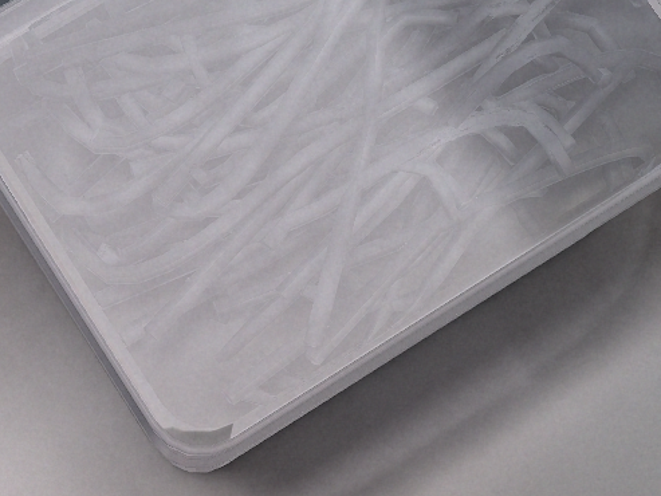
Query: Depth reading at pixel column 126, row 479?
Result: 39.6 centimeters
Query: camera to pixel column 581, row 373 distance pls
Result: 40.7 centimeters
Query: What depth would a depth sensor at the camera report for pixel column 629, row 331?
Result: 40.9 centimeters
